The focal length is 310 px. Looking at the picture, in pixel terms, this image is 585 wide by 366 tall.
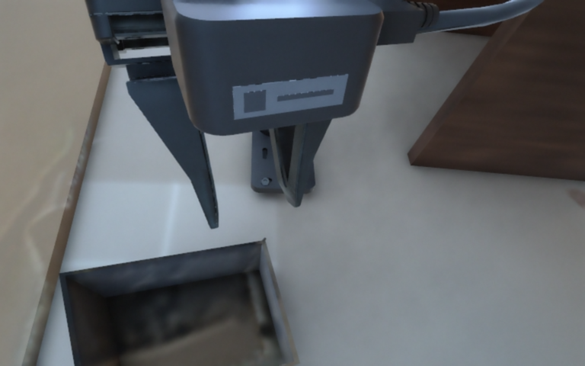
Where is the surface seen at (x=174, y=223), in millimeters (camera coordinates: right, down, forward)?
(-119, 41, 315)

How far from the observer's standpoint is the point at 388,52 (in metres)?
0.506

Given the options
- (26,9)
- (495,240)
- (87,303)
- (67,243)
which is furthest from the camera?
(26,9)

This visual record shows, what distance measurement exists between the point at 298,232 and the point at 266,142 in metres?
0.108

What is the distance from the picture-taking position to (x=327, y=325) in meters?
0.283

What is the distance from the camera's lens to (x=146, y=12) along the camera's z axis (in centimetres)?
10.2

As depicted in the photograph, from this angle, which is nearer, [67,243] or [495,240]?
[67,243]

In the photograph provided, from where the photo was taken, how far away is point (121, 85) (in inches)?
15.79

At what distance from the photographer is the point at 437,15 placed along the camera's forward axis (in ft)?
0.288

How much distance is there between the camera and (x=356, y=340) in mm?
279

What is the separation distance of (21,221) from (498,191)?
0.507 metres

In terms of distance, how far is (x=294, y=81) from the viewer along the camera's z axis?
6.3 centimetres

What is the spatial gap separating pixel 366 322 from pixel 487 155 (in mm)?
241

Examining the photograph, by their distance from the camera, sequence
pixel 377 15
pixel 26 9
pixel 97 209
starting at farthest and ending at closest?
pixel 26 9
pixel 97 209
pixel 377 15

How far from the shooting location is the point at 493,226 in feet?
1.175

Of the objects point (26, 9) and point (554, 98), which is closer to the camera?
point (554, 98)

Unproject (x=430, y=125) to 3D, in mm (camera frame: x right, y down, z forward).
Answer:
(153, -64, 347)

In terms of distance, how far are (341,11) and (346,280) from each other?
0.280 m

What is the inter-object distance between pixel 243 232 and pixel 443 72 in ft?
1.339

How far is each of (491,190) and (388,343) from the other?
0.233m

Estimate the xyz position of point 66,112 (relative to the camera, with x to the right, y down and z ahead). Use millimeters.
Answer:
(-250, -78, 347)

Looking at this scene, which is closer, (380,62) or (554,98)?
(554,98)

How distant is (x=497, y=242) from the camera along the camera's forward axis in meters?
0.348
